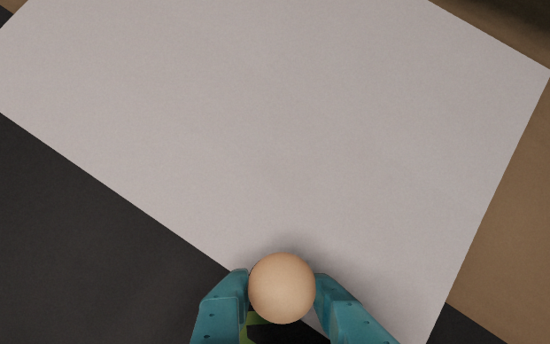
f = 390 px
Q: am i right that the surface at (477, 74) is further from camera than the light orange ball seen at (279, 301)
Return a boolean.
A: true
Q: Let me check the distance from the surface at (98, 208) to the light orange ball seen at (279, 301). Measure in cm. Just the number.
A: 12.6
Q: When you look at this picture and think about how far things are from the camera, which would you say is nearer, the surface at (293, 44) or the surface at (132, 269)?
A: surface at (132, 269)
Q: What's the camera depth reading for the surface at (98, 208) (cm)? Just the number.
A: 20.9
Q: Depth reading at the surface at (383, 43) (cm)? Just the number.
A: 24.3
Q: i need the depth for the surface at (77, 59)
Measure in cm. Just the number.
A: 22.9
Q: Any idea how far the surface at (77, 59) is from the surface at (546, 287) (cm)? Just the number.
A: 29.5
